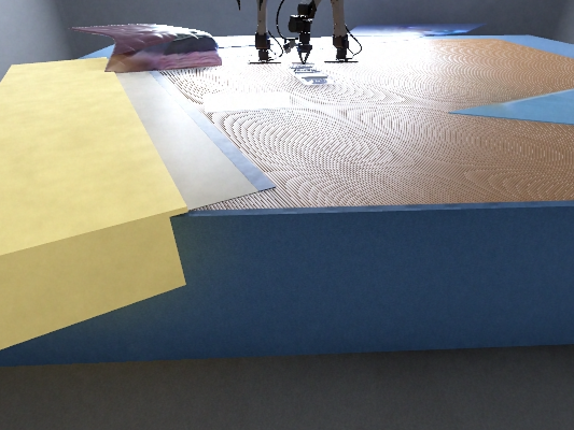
- Work out whether the white sheet seen at (250, 104) or the spot at pixel (529, 339) is the more distant one.
[1] the spot at pixel (529, 339) [2] the white sheet seen at (250, 104)
- 2
- Is the spot at pixel (228, 140) more than 200 cm from where the picture was taken?
[1] No [2] Yes
- 1
- Where along the depth axis is the spot at pixel (501, 334), counting from the camera?
[1] 188 cm [2] 99 cm
- 2
- The spot at pixel (215, 224) is how far from the camera?
[1] 74 cm [2] 161 cm
- 1
- Which is the far one, the spot at pixel (343, 392) or the spot at pixel (427, 224)?
[1] the spot at pixel (343, 392) [2] the spot at pixel (427, 224)
- 1
- i need the depth for the spot at pixel (31, 412)
[1] 89 cm [2] 42 cm
- 1
- The spot at pixel (228, 140) is how far from the white sheet seen at (250, 104)?
[1] 172 cm [2] 36 cm [3] 79 cm [4] 377 cm
- 2
